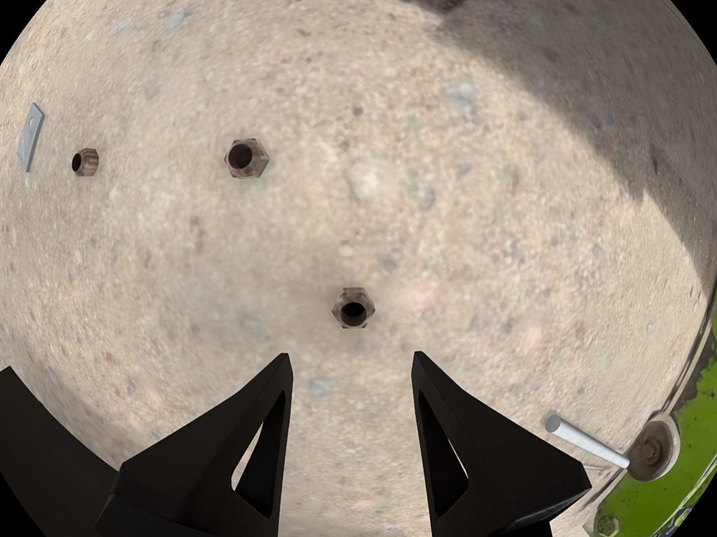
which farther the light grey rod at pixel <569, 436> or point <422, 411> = The light grey rod at pixel <569, 436>.
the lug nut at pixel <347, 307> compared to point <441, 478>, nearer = Point <441, 478>.
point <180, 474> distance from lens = 3.6 centimetres.
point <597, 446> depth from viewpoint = 17.1 centimetres.
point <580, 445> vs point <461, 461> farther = Point <580, 445>.
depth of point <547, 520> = 3.7 centimetres.
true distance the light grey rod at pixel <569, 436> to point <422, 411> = 19.6 centimetres.
